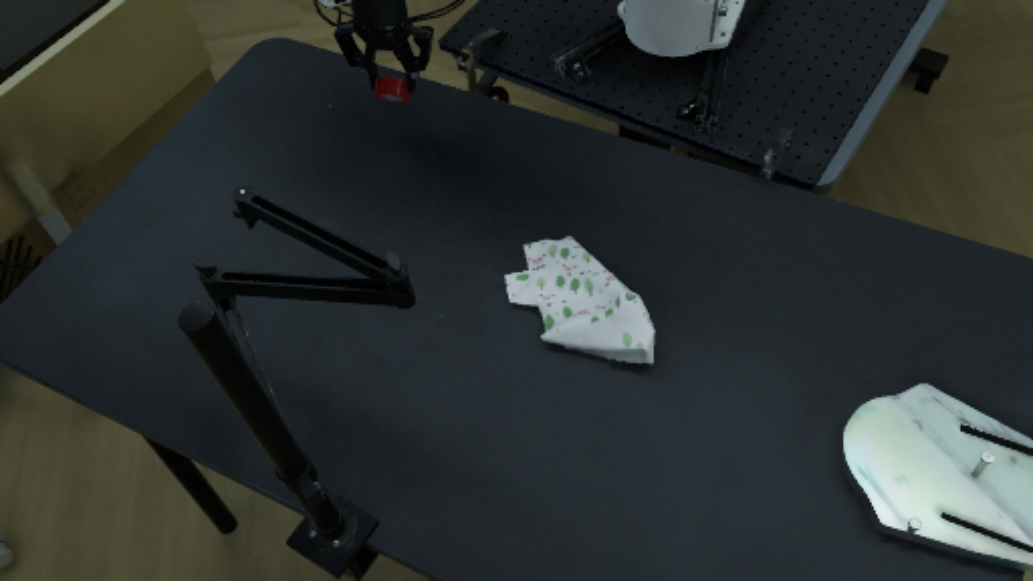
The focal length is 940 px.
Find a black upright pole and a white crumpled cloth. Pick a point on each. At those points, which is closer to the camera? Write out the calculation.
Black upright pole: pixel (247, 388), depth ~ 79.6 cm
White crumpled cloth: pixel (561, 285), depth ~ 123.0 cm
Compare the depths: 79.6 < 123.0
Closer: black upright pole
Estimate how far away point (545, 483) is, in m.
1.084
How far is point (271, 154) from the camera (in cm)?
143.9
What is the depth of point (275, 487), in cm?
110.9
